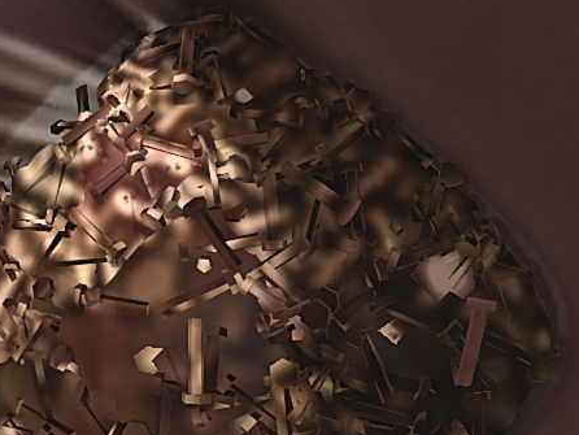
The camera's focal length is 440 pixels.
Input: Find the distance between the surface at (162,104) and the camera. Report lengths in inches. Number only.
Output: 3.2
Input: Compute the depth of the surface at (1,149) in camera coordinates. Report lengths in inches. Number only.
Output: 3.2
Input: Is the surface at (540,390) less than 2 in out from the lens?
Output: nope
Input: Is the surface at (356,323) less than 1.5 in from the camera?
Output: nope
